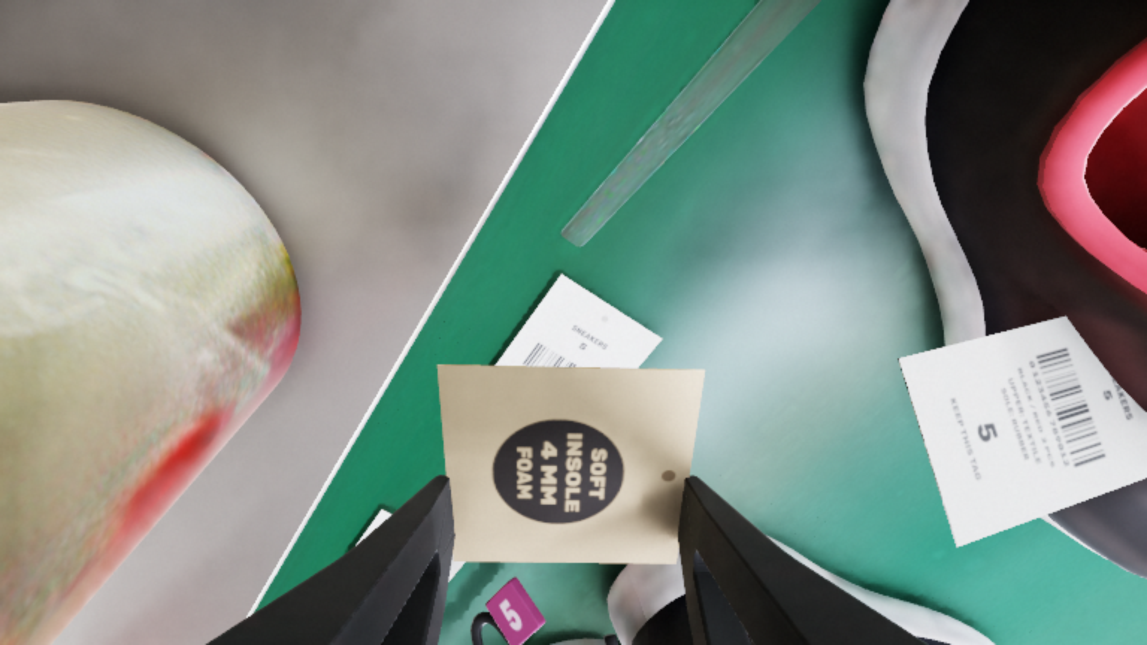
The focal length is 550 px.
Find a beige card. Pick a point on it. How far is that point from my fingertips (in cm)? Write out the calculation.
Where the fingertips would meet: pixel (567, 498), depth ≈ 11.5 cm
Beige card: pixel (557, 481), depth ≈ 10.9 cm
Ahead = object depth − fingertip depth = 10.9 − 11.5 = -0.6 cm
Right of the fingertips ≈ -0.2 cm
Down from the fingertips ≈ -0.5 cm
Distance = √(ahead² + right² + down²) = √((-0.6)² + (-0.2)² + (-0.5)²) = 0.8 cm
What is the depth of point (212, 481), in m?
0.21
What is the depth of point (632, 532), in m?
0.12
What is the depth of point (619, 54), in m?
0.17
